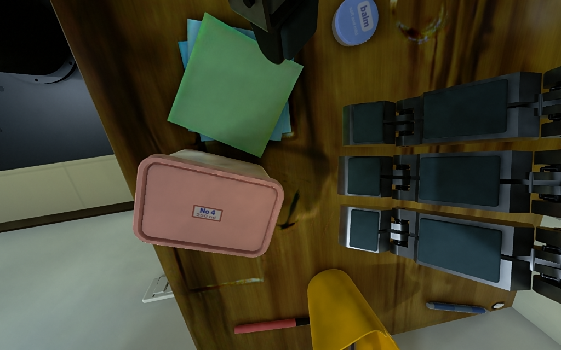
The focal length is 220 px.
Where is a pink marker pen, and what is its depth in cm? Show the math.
Location: (248, 328)
Edges: (234, 329), (295, 322)
Span in the image = sqrt((295 - 234)^2 + (329 - 322)^2) = 61 px
Actual span ≈ 8.9 cm
Distance = focal length * actual span / span in the image = 220 * 8.9 / 61 = 32.1 cm
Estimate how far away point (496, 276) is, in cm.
9.2
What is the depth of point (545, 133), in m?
0.09
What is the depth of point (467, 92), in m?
0.10
